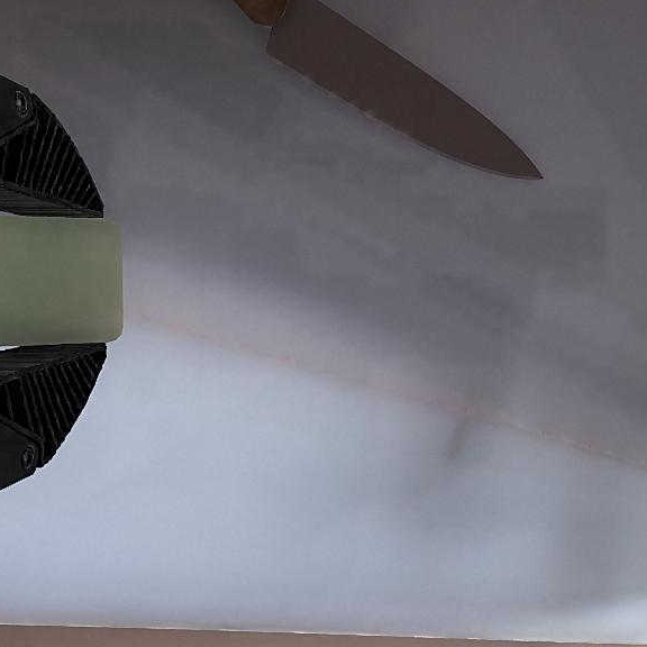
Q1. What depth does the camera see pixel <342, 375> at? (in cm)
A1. 30.0 cm

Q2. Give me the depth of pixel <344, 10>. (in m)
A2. 0.287 m

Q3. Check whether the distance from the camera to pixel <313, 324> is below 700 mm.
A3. yes

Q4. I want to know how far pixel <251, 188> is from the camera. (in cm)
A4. 26.7 cm

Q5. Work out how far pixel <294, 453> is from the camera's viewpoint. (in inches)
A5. 11.4 in

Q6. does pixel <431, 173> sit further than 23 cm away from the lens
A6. yes

